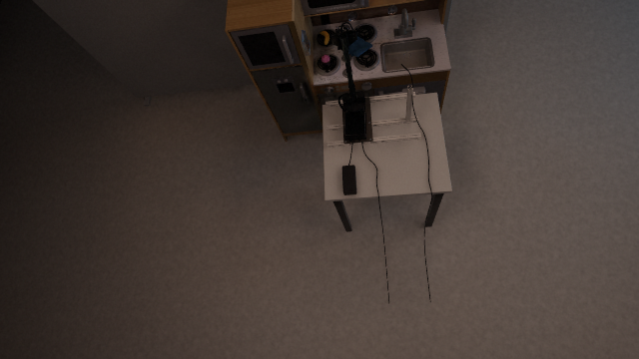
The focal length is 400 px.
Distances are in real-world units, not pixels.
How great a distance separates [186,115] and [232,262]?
45.49 inches

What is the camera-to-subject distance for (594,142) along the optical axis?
91.22 inches

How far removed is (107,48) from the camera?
96.61 inches

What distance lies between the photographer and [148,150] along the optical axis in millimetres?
2820

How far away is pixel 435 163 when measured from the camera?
1723 millimetres

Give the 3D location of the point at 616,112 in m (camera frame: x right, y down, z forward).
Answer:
(1.757, -0.399, 2.359)

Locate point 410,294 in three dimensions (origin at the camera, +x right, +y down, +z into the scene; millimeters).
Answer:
(500, 632, 2184)

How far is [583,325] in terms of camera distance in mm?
1997

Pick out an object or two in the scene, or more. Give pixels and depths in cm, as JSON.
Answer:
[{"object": "freezer door", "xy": [275, 40], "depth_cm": 174.8}, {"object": "power supply", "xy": [349, 180], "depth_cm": 172.2}, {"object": "gray fridge door", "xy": [290, 84], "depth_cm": 213.2}]

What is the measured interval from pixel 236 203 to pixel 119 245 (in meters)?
0.813

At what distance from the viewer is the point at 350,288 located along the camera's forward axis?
2.248 meters

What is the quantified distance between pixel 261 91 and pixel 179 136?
0.987 meters

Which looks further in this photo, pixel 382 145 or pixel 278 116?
pixel 278 116

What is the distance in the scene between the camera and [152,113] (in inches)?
115.46

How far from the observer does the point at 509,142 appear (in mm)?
2402

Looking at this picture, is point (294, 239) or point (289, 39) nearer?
point (289, 39)

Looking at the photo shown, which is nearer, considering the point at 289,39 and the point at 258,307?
the point at 289,39

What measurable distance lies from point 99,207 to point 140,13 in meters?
1.328
